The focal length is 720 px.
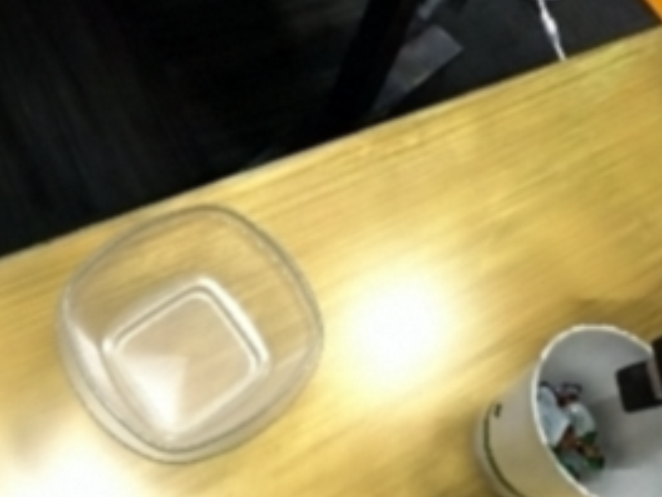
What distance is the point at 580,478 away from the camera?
43.0 centimetres

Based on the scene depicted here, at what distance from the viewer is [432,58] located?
1.40 metres

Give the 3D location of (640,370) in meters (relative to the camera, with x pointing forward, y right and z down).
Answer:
(0.358, 0.154, 0.059)

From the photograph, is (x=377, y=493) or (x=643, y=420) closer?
(x=643, y=420)

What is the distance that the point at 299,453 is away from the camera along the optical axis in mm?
423

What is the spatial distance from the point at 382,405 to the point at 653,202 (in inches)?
11.10

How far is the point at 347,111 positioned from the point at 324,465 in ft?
2.95

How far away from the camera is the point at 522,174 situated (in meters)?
0.54

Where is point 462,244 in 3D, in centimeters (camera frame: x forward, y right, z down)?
(50.2, 9.3, -0.4)

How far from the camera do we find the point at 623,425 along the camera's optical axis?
409 mm

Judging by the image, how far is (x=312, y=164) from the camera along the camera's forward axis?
500 millimetres

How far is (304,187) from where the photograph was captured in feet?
1.61

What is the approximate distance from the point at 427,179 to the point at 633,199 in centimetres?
17.2

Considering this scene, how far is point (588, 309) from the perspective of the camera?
505mm

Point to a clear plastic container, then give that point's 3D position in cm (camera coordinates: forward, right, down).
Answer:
(144,345), at (42.3, -10.4, 5.3)

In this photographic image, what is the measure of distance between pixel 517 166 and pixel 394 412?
0.21 metres
